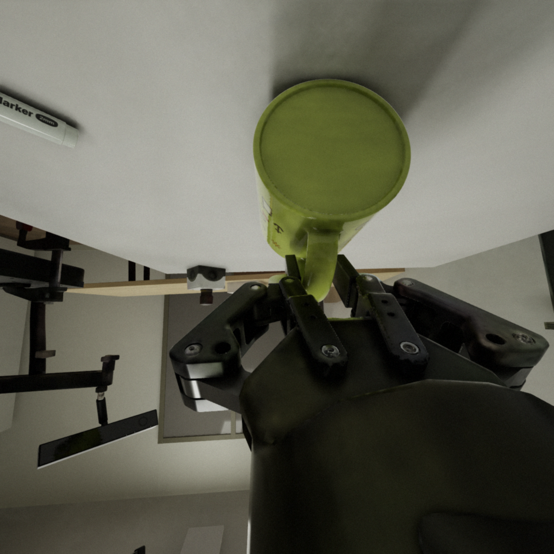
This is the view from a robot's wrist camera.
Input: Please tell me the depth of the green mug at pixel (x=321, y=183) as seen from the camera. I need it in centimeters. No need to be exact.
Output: 12 centimeters
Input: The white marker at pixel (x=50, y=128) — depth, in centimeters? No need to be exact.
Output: 15 centimeters
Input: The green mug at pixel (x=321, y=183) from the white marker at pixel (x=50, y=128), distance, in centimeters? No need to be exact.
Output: 17 centimeters
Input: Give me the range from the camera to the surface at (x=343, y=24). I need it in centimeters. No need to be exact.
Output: 11 centimeters
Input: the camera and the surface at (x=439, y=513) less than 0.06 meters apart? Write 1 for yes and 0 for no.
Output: 1
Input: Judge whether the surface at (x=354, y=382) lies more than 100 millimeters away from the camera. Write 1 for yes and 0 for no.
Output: 0
